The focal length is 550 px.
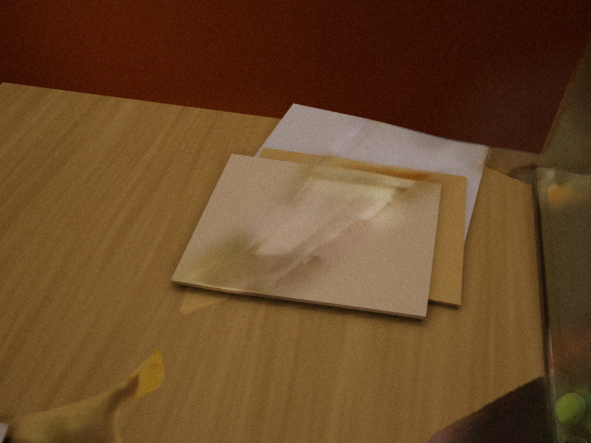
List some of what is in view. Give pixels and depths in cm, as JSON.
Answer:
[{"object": "pale papers", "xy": [338, 191], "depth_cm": 36.7}]

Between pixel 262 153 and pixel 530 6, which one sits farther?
pixel 530 6

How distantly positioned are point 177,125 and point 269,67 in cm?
91.3

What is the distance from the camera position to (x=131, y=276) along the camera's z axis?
13.05 inches

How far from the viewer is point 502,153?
40.3cm

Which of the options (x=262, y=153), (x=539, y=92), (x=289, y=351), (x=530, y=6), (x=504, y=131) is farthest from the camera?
(x=504, y=131)

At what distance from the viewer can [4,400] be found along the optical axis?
0.913 feet

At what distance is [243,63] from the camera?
1.309 m

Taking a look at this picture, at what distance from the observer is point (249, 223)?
1.144ft

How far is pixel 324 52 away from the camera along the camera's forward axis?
1.237m

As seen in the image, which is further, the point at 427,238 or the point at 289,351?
the point at 427,238

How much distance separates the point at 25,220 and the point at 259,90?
1.043m

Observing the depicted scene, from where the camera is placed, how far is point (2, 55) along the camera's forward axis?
1.474 m

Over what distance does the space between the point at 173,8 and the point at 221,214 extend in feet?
3.405

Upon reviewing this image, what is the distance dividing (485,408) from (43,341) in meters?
0.235

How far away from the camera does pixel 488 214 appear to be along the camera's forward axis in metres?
0.361

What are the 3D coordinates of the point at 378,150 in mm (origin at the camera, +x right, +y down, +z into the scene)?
(61, -52, 404)

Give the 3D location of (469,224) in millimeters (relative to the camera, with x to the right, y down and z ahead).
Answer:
(112, 2, 355)
